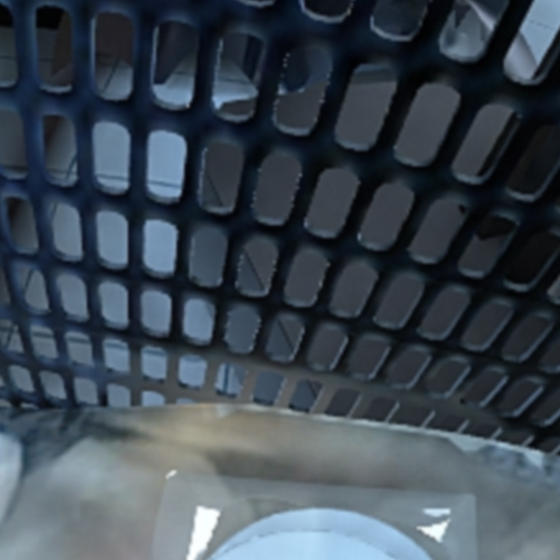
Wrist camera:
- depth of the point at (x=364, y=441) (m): 0.191
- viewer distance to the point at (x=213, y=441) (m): 0.189
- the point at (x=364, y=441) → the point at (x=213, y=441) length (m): 0.047
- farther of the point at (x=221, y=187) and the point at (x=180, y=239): point at (x=221, y=187)
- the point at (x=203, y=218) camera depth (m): 0.154
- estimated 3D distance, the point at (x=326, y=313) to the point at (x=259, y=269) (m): 0.443
